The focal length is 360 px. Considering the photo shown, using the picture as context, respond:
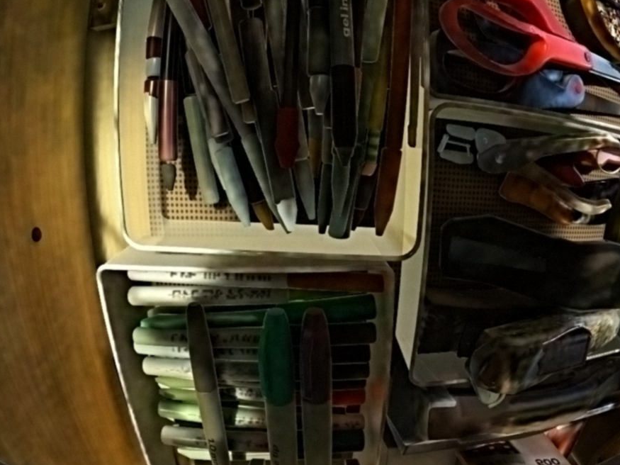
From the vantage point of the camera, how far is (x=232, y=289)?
18.2cm

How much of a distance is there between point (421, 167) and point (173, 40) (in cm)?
13.5

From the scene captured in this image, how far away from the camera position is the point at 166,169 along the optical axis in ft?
0.543

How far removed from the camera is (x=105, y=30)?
17.1 cm

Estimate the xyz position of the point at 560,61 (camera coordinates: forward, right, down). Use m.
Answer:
(0.156, 0.149, -0.100)

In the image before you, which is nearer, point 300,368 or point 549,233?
point 300,368

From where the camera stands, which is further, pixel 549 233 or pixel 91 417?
pixel 549 233

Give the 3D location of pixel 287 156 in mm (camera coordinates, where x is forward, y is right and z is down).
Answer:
(149, -10, -32)

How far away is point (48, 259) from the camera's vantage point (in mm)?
159

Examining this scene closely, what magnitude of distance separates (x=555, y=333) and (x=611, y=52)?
189mm

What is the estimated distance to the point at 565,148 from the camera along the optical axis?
156 mm

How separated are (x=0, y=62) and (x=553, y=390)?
358mm

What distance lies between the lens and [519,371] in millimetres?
153

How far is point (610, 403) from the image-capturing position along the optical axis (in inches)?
7.07

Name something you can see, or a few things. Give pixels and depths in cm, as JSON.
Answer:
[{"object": "red handled scissors", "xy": [546, 35], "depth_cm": 15.0}]

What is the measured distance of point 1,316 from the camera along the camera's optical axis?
0.118 metres

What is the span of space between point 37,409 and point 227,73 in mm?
196
